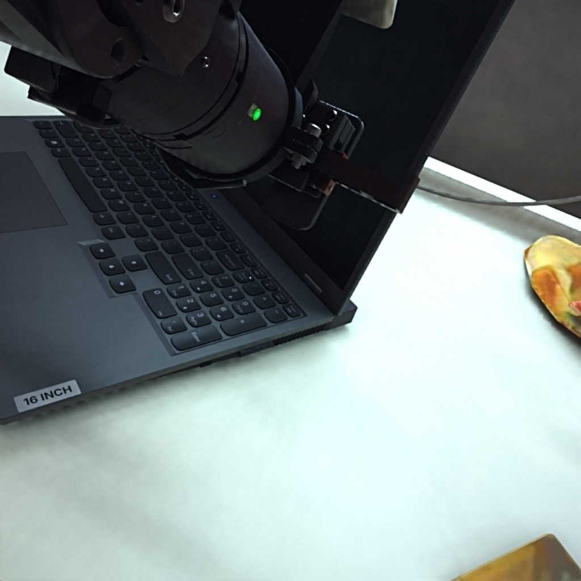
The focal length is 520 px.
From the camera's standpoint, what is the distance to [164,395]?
328 mm

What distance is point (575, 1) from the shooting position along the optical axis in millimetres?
599

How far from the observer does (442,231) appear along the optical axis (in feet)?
2.019

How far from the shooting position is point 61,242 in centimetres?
38.4

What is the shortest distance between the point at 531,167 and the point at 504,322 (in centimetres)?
31.3

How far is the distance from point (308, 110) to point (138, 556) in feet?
0.746

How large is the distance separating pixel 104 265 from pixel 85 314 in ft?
0.175

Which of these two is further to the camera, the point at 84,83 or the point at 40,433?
the point at 40,433

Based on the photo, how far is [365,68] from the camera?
0.358 m

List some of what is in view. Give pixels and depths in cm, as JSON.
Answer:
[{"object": "grey cable", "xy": [546, 203], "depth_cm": 68.0}]

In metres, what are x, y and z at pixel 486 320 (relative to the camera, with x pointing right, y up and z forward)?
(0.187, -0.028, 0.492)

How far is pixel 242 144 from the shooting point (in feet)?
0.671

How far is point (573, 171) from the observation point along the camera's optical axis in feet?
2.260

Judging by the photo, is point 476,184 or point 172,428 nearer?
point 172,428

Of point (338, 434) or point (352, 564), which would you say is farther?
point (338, 434)

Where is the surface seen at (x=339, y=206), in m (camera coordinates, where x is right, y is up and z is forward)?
(0.036, 0.063, 0.387)

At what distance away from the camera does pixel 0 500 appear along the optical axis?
9.99 inches

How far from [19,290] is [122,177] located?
17.5 cm
